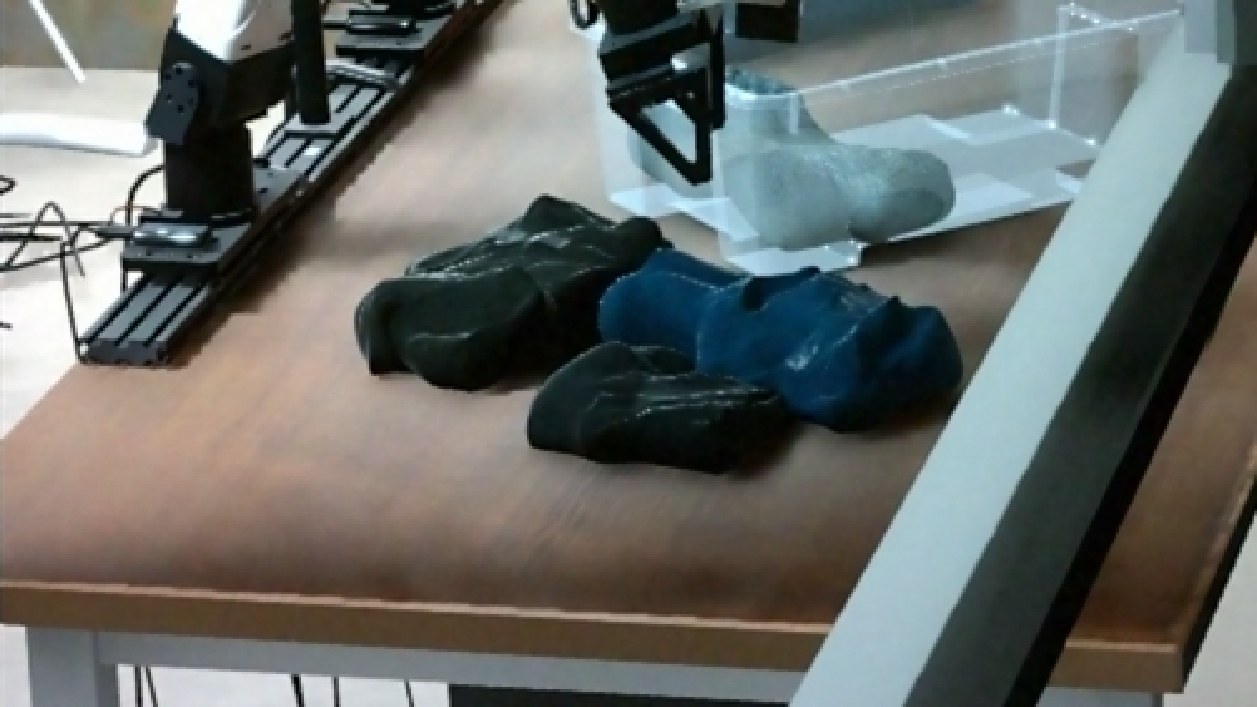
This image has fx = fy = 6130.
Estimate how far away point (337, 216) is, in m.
4.36
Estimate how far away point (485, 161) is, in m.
4.47
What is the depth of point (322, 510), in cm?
380.8
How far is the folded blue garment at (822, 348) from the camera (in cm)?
402.7
